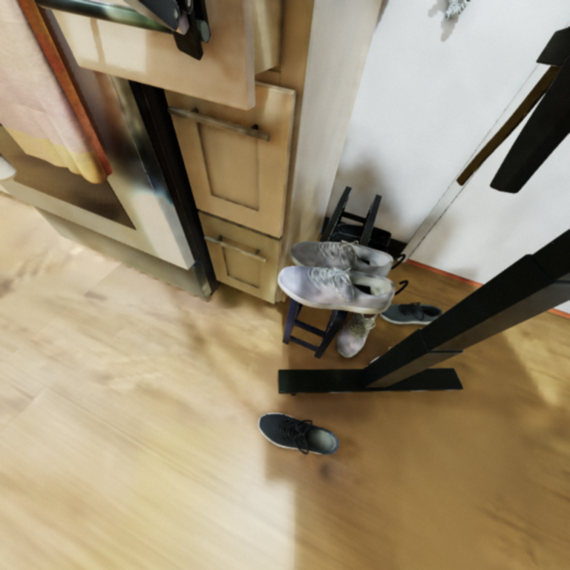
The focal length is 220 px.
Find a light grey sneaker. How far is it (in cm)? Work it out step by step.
Location: (307, 287)
Opposite edges: (277, 280), (396, 295)
Size in the image = sqrt((396 - 277)^2 + (295 - 280)^2) = 120 px
True size ≈ 29.4 cm
Depth = focal length * true size / size in the image = 220 * 29.4 / 120 = 53.9 cm
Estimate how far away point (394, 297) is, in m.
1.01
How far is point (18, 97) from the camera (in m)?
0.35
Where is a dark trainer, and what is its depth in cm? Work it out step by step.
Location: (287, 426)
Opposite edges: (258, 421), (339, 447)
Size in the image = sqrt((339 - 258)^2 + (447 - 421)^2) = 85 px
True size ≈ 23.6 cm
Depth = focal length * true size / size in the image = 220 * 23.6 / 85 = 61.1 cm
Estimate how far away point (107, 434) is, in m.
0.65
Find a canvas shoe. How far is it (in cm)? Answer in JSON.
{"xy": [360, 326], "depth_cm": 83.9}
